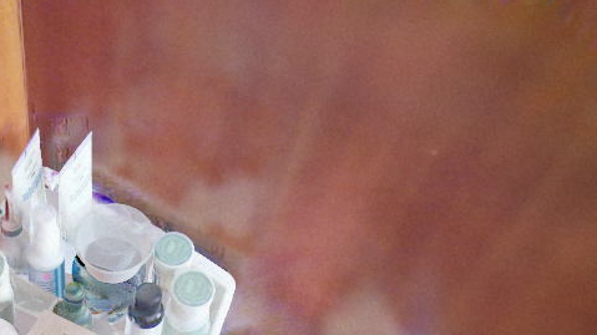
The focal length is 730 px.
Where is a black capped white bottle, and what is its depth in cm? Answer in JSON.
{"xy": [147, 321], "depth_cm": 53.1}
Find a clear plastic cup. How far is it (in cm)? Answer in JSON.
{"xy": [131, 235], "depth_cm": 54.7}
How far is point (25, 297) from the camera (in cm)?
56.5
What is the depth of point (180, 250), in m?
0.550
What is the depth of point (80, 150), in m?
0.526
